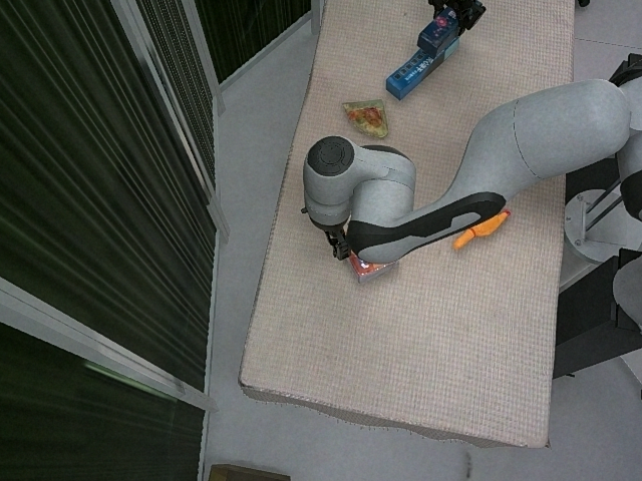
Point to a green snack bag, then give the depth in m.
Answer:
(360, 113), 1.346 m

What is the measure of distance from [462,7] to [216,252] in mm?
1031

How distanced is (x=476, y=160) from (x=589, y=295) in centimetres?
73.4

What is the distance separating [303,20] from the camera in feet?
7.219

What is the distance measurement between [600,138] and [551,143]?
53 mm

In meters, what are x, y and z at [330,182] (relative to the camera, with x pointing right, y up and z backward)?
(0.014, 0.086, -0.888)

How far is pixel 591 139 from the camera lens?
0.683 meters

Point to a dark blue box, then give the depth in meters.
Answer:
(436,43), 1.294 meters

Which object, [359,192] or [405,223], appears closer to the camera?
[405,223]

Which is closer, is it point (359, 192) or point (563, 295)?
point (359, 192)

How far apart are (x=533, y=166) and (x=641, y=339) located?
2.488ft

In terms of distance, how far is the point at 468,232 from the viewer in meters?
1.238

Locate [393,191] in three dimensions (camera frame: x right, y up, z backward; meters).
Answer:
(0.110, 0.073, -0.900)

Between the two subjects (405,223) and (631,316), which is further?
(631,316)

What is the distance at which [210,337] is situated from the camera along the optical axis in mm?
1788

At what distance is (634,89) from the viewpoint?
2.334 feet

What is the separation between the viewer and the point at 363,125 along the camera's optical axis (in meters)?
1.343

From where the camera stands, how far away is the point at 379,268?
3.936ft

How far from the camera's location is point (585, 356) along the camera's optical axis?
151.8cm
